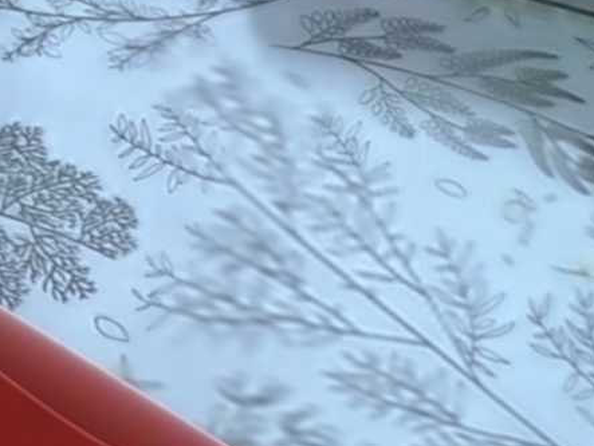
<question>How much distance separates the camera from the spot at pixel (490, 253)? Answer in m.</question>
<answer>0.776 metres</answer>
<question>Looking at this photo, what's the depth of the spot at pixel (419, 173)? Answer in m.</question>
<answer>0.787 metres</answer>
<question>Tell me how far into the scene the spot at pixel (567, 165) sits, measured from the camera. Answer in m.</question>
<answer>0.791 metres</answer>
<question>distance camera the spot at pixel (204, 103)
Answer in m.</question>
<answer>0.794 metres</answer>
<question>How far away from the viewer does the spot at pixel (160, 397) sit? Answer in m.</question>
<answer>0.749 metres</answer>
<question>Tell me the distance from the viewpoint to the spot at pixel (350, 208). Answer in m.</question>
<answer>0.780 metres</answer>
<question>Depth of the spot at pixel (306, 265) from the viewer? Answer in m.</question>
<answer>0.771 metres</answer>
<question>How far do you reckon the spot at pixel (306, 265) is from the spot at pixel (490, 253)? Answer in m.</question>
<answer>0.044 metres</answer>
